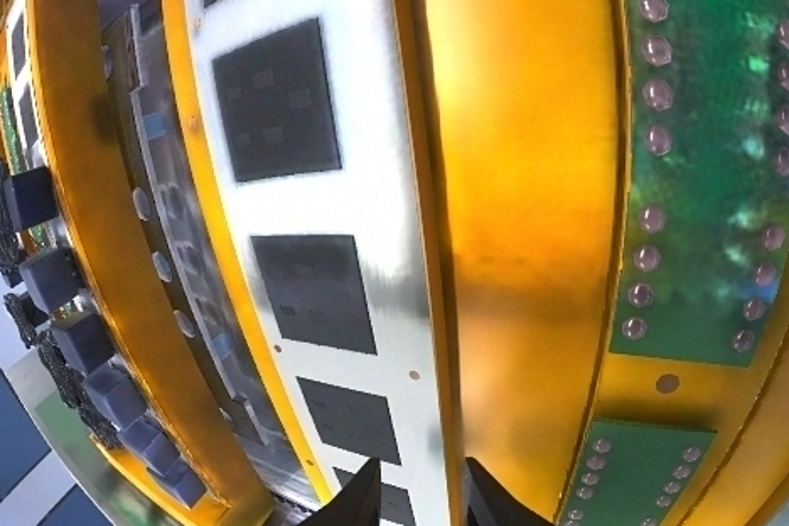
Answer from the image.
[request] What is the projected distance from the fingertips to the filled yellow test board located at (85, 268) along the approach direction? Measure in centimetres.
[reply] Something like 10 cm.
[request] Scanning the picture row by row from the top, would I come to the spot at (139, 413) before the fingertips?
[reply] Yes.
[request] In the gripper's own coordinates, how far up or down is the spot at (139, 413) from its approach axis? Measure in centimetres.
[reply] It's 7 cm down in the gripper's frame.
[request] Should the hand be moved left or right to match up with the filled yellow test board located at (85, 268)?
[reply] Should be left.
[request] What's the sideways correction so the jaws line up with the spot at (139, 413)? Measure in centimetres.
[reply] 22 cm left.
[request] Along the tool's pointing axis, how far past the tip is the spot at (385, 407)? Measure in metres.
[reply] 0.02 m.
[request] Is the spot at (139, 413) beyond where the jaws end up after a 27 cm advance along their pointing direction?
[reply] no
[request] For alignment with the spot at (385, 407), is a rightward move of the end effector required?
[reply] no
